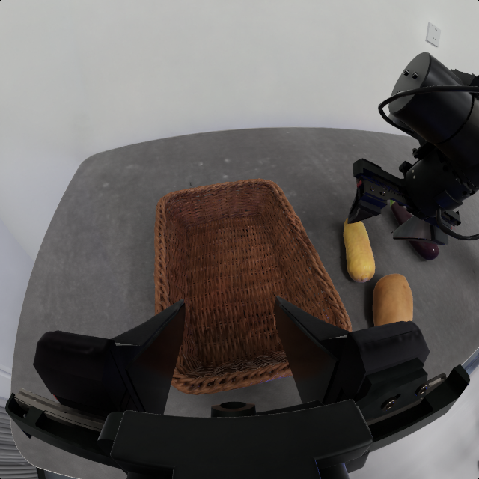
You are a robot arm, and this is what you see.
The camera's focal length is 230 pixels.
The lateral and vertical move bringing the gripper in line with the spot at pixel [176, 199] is 80 mm to the left and 46 mm up.
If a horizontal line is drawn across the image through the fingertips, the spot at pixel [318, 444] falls below it.
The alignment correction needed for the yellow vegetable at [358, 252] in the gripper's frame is 184 mm to the right and 21 mm down.
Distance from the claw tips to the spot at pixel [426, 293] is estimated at 363 mm.
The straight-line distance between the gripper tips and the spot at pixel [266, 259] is 201 mm.
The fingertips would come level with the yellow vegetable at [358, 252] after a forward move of 160 mm.
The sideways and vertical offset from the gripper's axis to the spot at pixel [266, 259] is 53 mm to the right and 37 mm down.
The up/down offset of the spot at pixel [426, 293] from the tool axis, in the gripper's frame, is 89 mm down.
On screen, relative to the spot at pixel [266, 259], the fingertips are lower.
